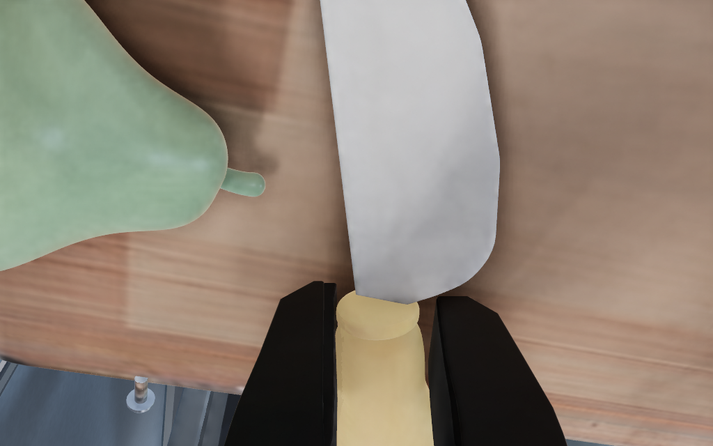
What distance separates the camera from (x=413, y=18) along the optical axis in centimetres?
7.9

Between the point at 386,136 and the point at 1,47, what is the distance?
51 mm

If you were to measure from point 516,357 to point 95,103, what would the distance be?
0.248 ft

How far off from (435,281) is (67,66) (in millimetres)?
68

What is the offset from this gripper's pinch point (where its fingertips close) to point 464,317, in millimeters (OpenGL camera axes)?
(15, 5, 11)

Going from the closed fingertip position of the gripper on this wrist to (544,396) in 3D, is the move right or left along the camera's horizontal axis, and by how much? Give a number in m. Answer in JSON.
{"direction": "right", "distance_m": 0.024}

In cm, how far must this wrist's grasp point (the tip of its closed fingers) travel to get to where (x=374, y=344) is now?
1.0

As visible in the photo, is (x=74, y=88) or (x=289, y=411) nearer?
(x=74, y=88)

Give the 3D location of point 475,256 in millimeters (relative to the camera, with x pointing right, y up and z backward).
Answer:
(21, -6, -102)

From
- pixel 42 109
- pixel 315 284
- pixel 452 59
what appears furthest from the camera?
pixel 315 284

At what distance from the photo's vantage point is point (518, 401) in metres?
0.09

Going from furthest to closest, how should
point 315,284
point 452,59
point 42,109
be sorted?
point 315,284 > point 452,59 > point 42,109

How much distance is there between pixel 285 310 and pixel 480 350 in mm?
35

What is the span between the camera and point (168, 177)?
0.265 ft

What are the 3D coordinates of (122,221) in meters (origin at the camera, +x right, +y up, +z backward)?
(-0.033, 0.000, -0.081)

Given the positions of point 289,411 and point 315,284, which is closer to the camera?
point 289,411

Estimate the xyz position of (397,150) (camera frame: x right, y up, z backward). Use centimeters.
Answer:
(0.7, 1.1, -9.0)

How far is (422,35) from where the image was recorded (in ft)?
0.27

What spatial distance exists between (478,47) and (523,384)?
0.175 ft

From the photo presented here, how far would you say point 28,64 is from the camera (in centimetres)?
6.2

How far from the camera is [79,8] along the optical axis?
0.238ft

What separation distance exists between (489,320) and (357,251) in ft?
0.09

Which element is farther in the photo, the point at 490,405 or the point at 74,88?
the point at 490,405

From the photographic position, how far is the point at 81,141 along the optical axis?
0.07 meters

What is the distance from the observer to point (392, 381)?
0.11 m

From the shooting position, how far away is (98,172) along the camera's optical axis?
7.1 centimetres
